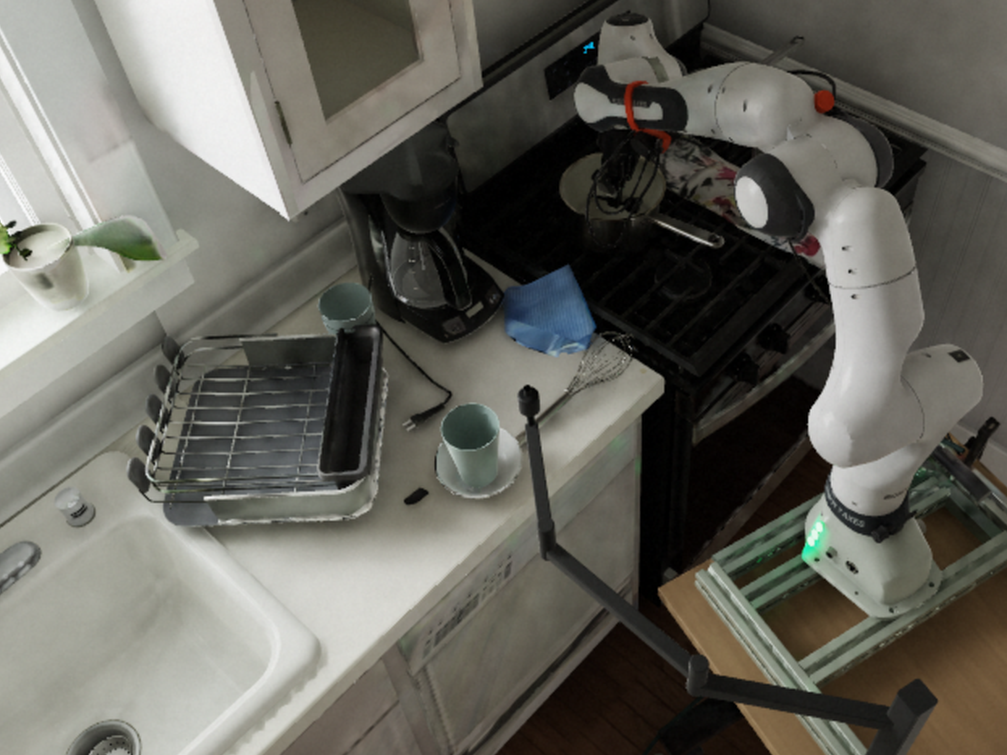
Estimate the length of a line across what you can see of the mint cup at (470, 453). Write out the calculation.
Physical size ≈ 13.3 cm
Edge pixels: (470, 404), (470, 486)
Apparent size = 486 - 404 = 82 px
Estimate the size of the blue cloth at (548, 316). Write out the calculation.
Physical size ≈ 15.0 cm
Edge pixels: (507, 333), (586, 302)
Apparent size = sqrt((586 - 507)^2 + (333 - 302)^2) = 85 px
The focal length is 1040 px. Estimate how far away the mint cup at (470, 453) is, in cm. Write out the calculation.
Depth = focal length * physical size / apparent size = 1040 * 13.3 / 82 = 168.7 cm
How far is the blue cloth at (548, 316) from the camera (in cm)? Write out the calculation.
Depth = focal length * physical size / apparent size = 1040 * 15.0 / 85 = 183.5 cm
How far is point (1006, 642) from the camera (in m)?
1.587
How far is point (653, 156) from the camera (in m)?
1.720
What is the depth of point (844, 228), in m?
1.287
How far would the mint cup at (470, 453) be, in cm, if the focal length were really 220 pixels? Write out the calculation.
Depth = focal length * physical size / apparent size = 220 * 13.3 / 82 = 35.7 cm
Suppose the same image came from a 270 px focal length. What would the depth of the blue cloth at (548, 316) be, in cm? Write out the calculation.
Depth = focal length * physical size / apparent size = 270 * 15.0 / 85 = 47.6 cm
